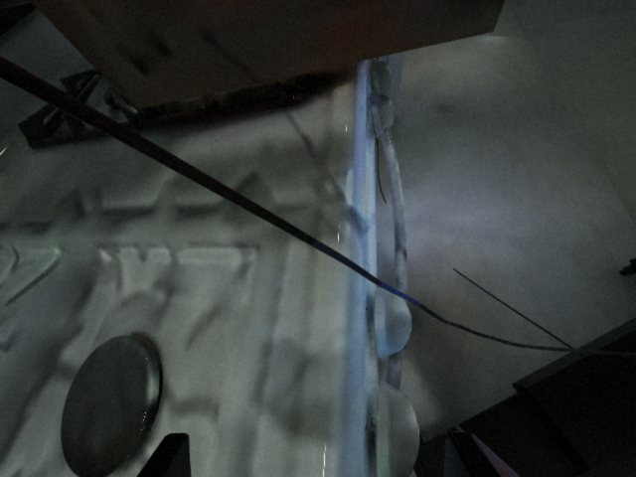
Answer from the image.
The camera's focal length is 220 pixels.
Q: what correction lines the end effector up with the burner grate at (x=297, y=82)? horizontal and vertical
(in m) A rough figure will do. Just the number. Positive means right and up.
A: -0.02, +0.22
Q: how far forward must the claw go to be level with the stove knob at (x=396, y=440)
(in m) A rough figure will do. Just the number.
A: 0.06
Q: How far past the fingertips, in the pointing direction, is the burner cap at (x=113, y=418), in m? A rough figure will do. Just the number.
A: 0.06
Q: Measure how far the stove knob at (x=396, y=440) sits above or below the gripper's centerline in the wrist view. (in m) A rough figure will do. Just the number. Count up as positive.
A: -0.08
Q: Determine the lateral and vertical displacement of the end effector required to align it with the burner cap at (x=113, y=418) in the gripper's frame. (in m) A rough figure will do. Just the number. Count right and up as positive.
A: -0.13, -0.06
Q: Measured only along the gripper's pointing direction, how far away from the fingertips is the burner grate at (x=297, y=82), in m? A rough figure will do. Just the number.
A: 0.19
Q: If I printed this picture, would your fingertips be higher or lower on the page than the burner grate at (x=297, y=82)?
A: lower
